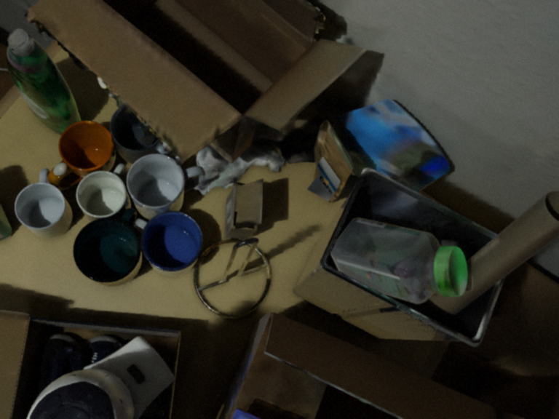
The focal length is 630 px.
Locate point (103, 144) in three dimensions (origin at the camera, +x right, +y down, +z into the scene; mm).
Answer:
(-307, -114, 1107)

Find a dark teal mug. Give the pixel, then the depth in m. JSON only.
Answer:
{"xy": [100, 244], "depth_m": 1.083}

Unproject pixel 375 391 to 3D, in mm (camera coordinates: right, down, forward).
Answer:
(116, 219, 762)

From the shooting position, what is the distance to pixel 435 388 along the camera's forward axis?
826 millimetres

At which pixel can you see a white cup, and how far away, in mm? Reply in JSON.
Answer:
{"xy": [43, 202], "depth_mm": 1086}

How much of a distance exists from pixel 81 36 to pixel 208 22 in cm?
30.2

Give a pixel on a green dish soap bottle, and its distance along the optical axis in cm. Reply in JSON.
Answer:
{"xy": [36, 86], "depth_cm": 93.3}

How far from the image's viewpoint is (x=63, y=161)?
1032 mm

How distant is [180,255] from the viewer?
109.8 centimetres

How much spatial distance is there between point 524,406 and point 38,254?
91.8 cm

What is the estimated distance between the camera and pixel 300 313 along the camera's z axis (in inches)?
43.67

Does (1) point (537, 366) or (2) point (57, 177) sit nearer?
(2) point (57, 177)

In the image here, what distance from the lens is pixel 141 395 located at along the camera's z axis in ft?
2.187

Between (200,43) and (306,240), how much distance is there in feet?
1.283

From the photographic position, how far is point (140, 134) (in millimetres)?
1140

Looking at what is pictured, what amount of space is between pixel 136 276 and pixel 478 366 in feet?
2.098

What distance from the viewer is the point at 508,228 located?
0.727 meters

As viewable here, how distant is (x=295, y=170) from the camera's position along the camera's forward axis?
3.844ft

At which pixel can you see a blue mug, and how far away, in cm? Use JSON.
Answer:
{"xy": [172, 246], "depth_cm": 110.0}

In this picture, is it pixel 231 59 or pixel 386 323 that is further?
pixel 231 59
